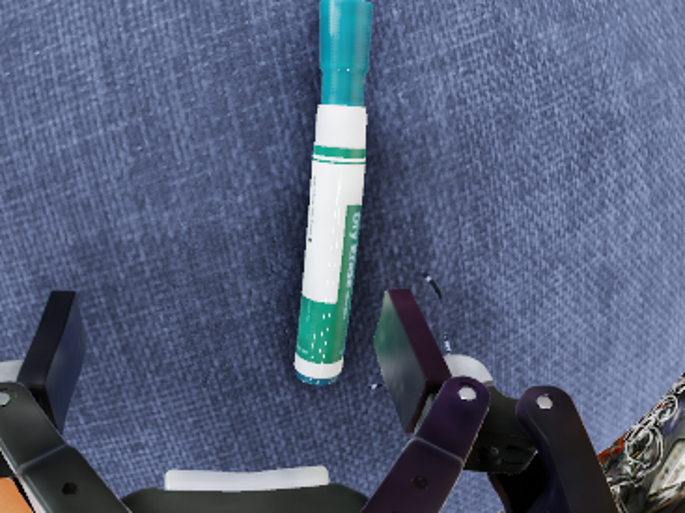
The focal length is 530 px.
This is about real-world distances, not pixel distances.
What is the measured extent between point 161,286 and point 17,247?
0.054 meters

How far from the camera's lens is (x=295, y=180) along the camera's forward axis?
181 mm

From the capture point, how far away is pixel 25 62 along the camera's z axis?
14.4 cm

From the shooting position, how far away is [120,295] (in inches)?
6.94

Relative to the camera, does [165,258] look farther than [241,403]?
No

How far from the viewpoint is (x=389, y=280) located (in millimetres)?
202

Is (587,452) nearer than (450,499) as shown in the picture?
Yes

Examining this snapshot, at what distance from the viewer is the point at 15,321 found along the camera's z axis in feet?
0.552

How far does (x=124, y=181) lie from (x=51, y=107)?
0.119 feet

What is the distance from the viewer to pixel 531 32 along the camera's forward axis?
191 millimetres

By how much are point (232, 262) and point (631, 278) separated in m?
0.194

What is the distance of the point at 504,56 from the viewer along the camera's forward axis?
0.625 ft

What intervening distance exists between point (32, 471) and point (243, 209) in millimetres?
118

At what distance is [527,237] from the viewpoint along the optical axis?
8.46 inches

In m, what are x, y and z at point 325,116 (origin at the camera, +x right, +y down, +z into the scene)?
(-0.005, -0.044, 0.164)

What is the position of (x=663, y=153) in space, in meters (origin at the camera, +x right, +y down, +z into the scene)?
(0.161, -0.043, 0.228)
